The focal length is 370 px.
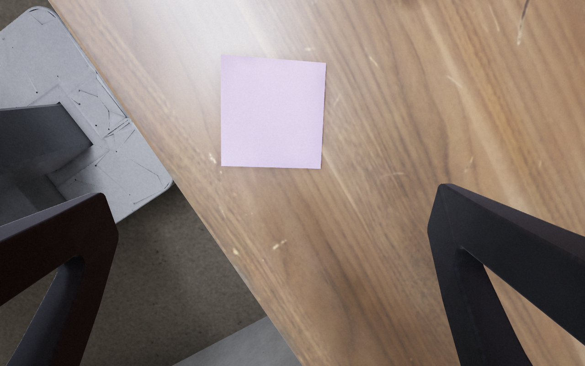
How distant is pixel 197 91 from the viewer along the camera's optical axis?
266mm

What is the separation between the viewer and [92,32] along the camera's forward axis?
0.839ft

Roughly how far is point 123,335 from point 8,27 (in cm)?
102.1

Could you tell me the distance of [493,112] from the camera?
0.885 ft

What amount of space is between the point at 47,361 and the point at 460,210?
82mm

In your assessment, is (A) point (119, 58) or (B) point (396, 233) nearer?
(A) point (119, 58)

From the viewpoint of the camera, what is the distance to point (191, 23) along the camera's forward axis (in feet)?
0.83

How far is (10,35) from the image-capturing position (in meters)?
0.84

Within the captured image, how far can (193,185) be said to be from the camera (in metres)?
0.28

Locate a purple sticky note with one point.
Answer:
(273, 100)

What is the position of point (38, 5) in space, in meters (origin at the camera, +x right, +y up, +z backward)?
(-0.717, 0.501, -1.047)

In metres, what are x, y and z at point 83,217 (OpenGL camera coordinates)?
(-0.043, -0.007, -0.077)

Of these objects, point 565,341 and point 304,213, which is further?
point 565,341

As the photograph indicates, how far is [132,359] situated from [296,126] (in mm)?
1411

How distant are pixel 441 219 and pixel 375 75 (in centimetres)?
20.2

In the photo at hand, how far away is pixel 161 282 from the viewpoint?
4.176ft

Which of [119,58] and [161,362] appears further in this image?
[161,362]

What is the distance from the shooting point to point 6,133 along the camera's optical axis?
0.68 meters
